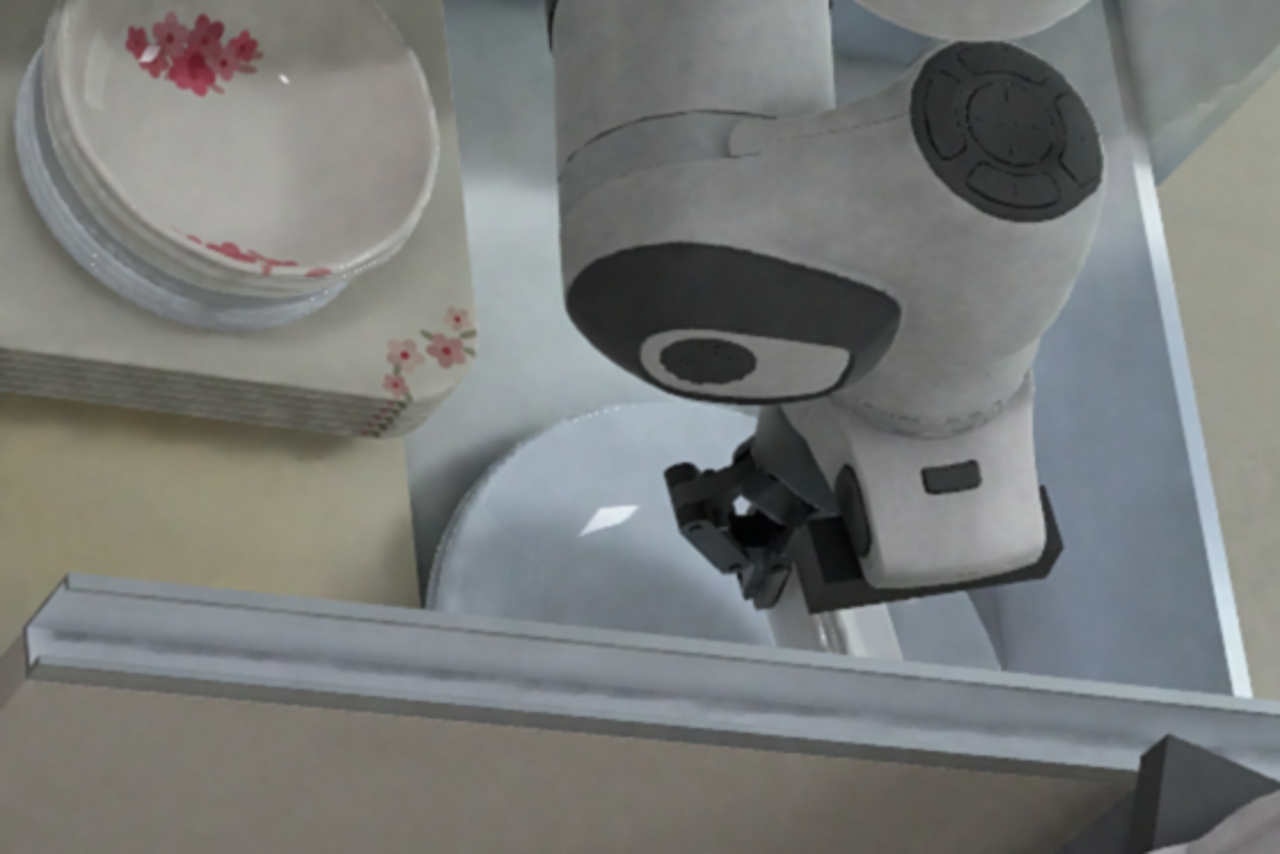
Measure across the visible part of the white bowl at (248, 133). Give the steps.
Actual size ≈ 15.9 cm
Edges: (62, 9), (428, 192)
Size in pixels = √((428 - 62)² + (192 - 9)²) = 409 px
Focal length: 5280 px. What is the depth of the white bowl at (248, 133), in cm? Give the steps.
Distance = focal length × actual size / size in pixels = 5280 × 15.9 / 409 = 205.3 cm
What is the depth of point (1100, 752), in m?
1.823
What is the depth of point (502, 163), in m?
2.242
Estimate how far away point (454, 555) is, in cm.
208.4
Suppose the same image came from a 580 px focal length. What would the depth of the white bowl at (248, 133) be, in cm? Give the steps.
Distance = focal length × actual size / size in pixels = 580 × 15.9 / 409 = 22.5 cm
